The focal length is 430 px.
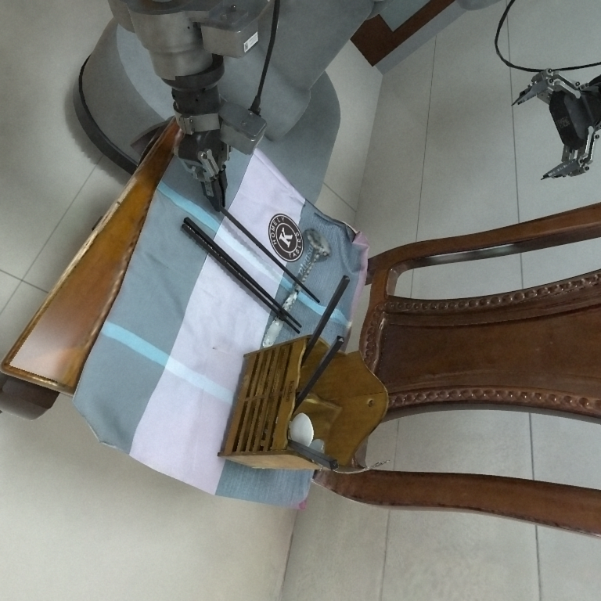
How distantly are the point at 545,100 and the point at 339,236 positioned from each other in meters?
0.374

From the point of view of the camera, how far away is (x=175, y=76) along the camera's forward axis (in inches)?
16.77

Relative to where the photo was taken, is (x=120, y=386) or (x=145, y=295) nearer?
(x=120, y=386)

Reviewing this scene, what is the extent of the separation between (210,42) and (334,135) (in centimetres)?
85.2

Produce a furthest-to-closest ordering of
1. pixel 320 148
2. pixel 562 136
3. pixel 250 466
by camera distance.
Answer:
1. pixel 320 148
2. pixel 562 136
3. pixel 250 466

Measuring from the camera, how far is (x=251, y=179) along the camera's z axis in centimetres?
67.5

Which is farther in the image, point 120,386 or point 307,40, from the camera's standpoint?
point 307,40

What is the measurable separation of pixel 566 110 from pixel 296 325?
1.611 ft

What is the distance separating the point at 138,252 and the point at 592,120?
643 mm

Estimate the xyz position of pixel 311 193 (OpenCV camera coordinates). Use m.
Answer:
(0.026, -0.265, 1.054)

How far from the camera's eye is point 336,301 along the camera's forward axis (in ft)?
1.519

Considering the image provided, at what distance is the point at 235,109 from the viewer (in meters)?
0.478

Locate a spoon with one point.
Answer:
(305, 436)

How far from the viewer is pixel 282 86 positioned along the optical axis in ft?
2.934

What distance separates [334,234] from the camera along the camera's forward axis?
0.794 m

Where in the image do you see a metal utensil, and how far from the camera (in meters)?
(314, 239), 0.721 meters

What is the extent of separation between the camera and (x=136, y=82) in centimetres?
79.3

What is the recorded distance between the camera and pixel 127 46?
79.3 cm

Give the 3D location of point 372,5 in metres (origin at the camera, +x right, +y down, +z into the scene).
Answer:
(0.153, -0.621, 0.896)

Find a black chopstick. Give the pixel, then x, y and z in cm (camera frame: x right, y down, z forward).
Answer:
(288, 271), at (-1.9, -4.4, 65.5)
